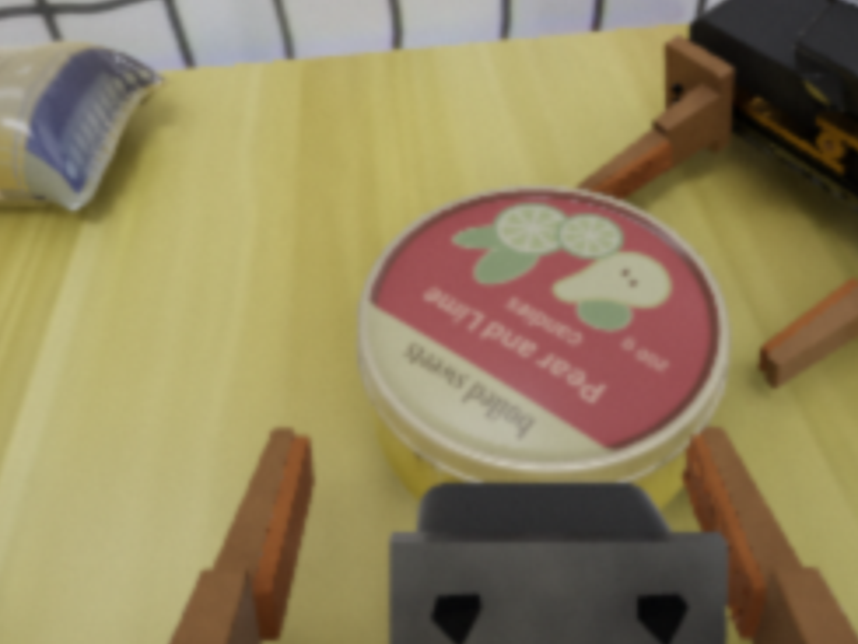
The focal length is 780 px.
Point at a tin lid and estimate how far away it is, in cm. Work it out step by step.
Pixel: (597, 334)
Endpoints: (357, 334), (731, 334)
Span in pixels = 731 − 357 = 374 px
True span ≈ 9.5 cm
Distance = focal length × true span / span in pixels = 780 × 9.5 / 374 = 19.8 cm
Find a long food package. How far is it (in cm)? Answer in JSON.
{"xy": [26, 134], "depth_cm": 27.6}
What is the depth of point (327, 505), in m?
0.209
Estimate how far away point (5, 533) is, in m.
0.207
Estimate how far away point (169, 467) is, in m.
0.219
